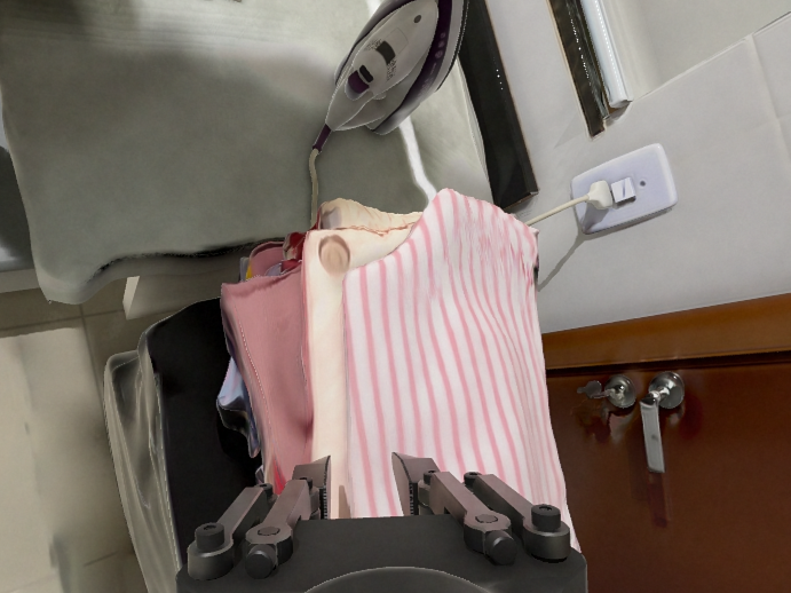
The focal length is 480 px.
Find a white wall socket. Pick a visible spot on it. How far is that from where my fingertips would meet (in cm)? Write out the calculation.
Where the fingertips would meet: at (361, 460), depth ≈ 22.5 cm
White wall socket: at (648, 199), depth ≈ 56.3 cm
Ahead = object depth − fingertip depth = 56.3 − 22.5 = 33.8 cm
Right of the fingertips ≈ 34.5 cm
Down from the fingertips ≈ -20.4 cm
Total distance = √(ahead² + right² + down²) = √(33.8² + 34.5² + (-20.4)²) = 52.4 cm
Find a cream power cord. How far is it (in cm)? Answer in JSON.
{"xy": [596, 194], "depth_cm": 58.7}
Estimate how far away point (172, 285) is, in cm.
99.9
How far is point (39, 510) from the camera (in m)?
1.131
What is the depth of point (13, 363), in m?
1.153
